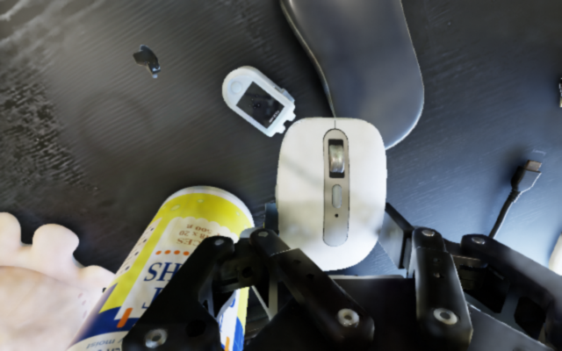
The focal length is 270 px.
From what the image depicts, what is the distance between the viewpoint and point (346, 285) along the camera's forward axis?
9.2 cm

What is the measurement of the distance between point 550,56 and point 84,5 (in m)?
0.398

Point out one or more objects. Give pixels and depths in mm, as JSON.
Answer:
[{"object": "white computer mouse", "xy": [312, 168], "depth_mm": 137}, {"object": "black cable", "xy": [518, 186], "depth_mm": 288}]

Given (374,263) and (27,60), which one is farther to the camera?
(374,263)

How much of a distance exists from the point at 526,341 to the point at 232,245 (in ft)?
0.311

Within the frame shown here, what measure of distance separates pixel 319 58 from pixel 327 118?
82mm

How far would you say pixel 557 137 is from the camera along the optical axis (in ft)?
0.915

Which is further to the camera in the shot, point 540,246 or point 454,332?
point 540,246

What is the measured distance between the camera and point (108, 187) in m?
0.288

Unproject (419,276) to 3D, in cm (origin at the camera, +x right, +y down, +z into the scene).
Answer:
(4.4, 3.2, 8.7)

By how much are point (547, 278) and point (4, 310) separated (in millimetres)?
399

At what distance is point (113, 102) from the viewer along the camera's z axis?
0.820 ft

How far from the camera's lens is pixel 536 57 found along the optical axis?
244 mm

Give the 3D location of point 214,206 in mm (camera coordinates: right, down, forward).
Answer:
(-62, 29, 257)

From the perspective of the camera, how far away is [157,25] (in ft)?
0.735

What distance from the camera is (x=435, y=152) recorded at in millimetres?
282

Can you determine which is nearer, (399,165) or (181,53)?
(181,53)

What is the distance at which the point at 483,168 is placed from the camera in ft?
0.958
